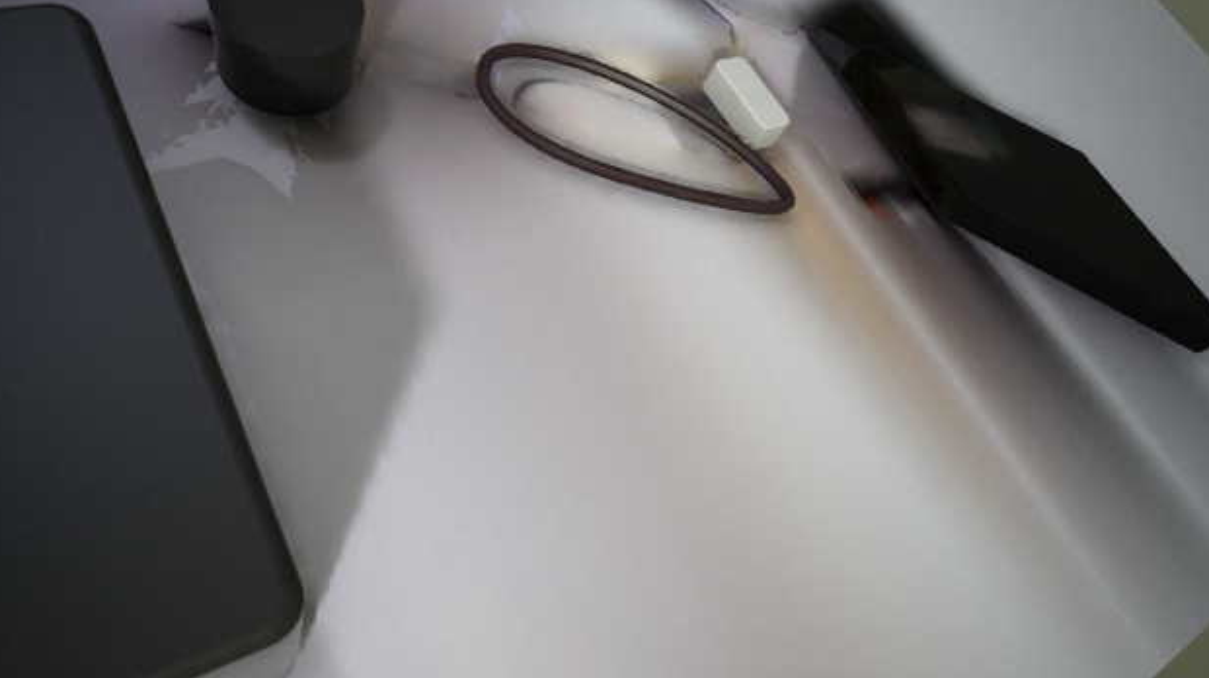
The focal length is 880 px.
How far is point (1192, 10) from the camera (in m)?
0.45
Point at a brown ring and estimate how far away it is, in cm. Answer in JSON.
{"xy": [634, 82], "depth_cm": 30.0}
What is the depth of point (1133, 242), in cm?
32.3
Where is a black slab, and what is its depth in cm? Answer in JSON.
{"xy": [1036, 221], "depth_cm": 31.3}
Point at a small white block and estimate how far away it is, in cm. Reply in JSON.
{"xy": [738, 86], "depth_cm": 30.2}
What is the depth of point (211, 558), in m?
0.14
